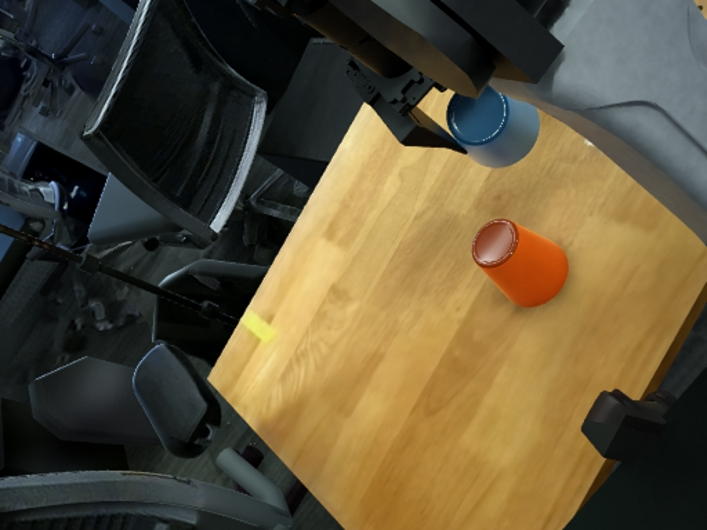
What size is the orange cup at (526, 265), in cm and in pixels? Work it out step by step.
Physical span ≈ 10.4 cm
Edge pixels: (486, 225), (556, 295)
Span in pixels = sqrt((556 - 486)^2 + (295 - 225)^2) = 99 px
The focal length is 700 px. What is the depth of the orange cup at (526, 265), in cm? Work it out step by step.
Depth = focal length * physical span / span in pixels = 700 * 10.4 / 99 = 73.5 cm
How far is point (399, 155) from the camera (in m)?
0.970
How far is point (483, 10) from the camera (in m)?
0.218
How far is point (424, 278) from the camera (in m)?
0.851
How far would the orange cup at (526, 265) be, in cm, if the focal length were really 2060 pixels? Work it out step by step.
Depth = focal length * physical span / span in pixels = 2060 * 10.4 / 99 = 216.4 cm
